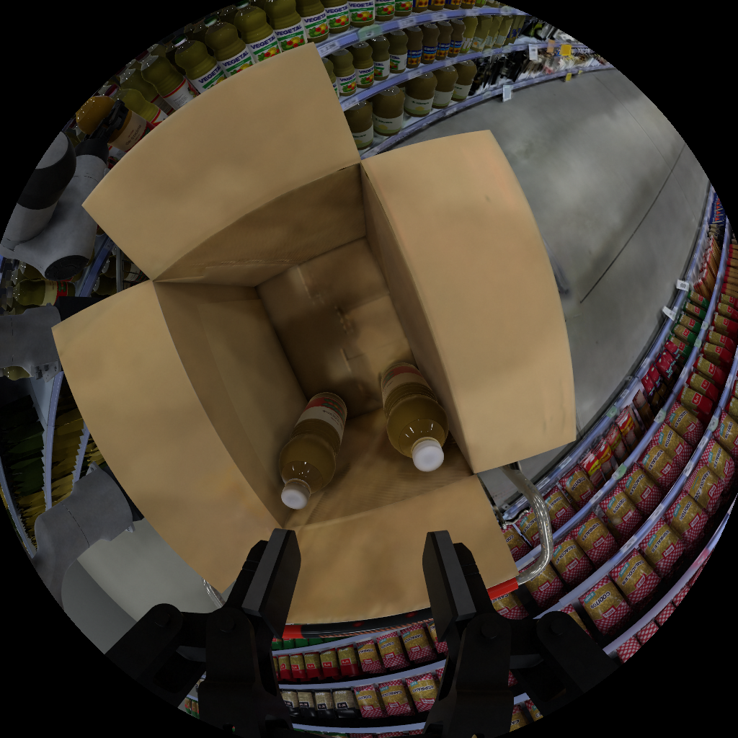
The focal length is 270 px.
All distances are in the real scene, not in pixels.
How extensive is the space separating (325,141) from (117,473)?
0.332m

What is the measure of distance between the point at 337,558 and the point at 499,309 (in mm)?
278

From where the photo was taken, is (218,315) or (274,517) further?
(218,315)

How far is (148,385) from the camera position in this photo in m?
0.192

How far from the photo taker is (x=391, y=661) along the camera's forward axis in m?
0.864

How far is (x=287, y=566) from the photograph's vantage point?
7.0 cm

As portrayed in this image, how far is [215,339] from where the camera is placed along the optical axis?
29.7 centimetres

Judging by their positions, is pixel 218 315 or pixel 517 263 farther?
pixel 218 315

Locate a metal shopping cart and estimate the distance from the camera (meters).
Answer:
(534, 499), 0.291 meters

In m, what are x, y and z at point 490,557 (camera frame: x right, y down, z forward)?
(0.104, 0.161, 0.173)

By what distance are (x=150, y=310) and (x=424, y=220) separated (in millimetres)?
267

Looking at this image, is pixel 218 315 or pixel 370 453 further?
pixel 370 453

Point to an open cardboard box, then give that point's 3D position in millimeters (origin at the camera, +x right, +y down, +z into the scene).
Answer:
(236, 347), at (-183, -29, 338)

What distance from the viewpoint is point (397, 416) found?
0.301 m

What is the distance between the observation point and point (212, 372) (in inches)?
10.62

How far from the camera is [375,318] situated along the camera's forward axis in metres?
0.481

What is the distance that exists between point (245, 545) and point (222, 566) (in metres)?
0.039

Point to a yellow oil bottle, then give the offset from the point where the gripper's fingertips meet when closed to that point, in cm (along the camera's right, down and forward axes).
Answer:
[313, 445], offset (-6.6, 2.8, 24.1)

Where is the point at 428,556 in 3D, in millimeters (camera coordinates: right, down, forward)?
(21, 66, 77)

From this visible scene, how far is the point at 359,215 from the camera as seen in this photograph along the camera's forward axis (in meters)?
0.319
